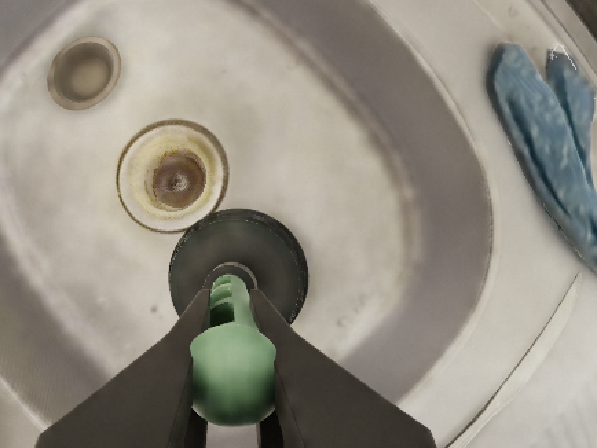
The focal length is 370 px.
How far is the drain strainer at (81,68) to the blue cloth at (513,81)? ~32.8 centimetres
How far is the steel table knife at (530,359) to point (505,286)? ~5.2 centimetres
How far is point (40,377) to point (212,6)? ~32.0 centimetres
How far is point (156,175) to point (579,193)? ~31.9 centimetres
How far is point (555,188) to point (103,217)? ~31.8 centimetres
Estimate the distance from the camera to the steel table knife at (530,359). ~18.3 centimetres
